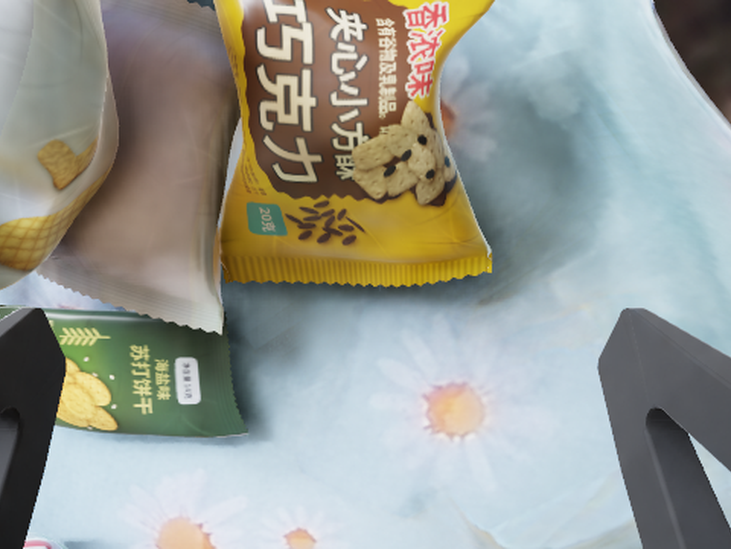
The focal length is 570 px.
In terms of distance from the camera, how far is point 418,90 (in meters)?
0.136

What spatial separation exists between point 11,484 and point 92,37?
8.9cm

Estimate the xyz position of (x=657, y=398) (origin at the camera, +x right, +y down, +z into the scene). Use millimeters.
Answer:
(40, 17, 81)

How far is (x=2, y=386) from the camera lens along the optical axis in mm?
73

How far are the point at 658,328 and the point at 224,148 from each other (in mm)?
137

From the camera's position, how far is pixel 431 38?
5.34 inches

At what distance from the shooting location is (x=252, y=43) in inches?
5.59

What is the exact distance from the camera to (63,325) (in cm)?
21.1

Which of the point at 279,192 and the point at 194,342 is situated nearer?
the point at 279,192

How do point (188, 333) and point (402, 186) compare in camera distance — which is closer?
point (402, 186)

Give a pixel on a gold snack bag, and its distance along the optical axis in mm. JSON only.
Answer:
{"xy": [375, 180], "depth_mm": 153}

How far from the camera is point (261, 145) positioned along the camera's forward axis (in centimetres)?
15.0

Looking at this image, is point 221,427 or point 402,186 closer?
point 402,186

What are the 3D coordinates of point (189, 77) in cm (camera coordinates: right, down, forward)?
(-5.3, -6.0, 16.7)

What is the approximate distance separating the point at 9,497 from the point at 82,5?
8.9 cm

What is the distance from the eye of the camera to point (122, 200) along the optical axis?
16.6cm

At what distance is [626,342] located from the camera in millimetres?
89

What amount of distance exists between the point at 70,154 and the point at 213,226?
5.6cm
